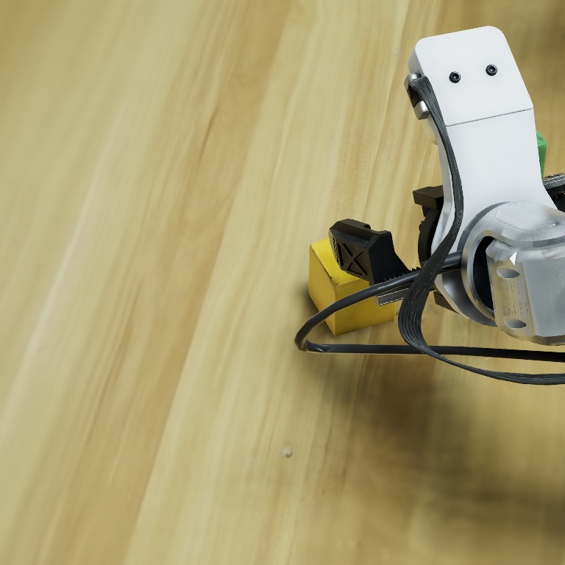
Question: Guess how far the spot at pixel column 251, row 1 is from the lens. [feet] Digits only.
Answer: 4.4

Question: camera to the spot at pixel column 261, row 127 distance pls
[feet] Digits only.
Answer: 4.0

Question: what's the real distance the spot at pixel column 261, row 127 to the spot at pixel column 251, row 1
[feet] Digits only.
Answer: 0.5

Question: Checking: how far is the spot at pixel column 84, row 13 from my camera right now, in feet? Digits only.
Answer: 4.4

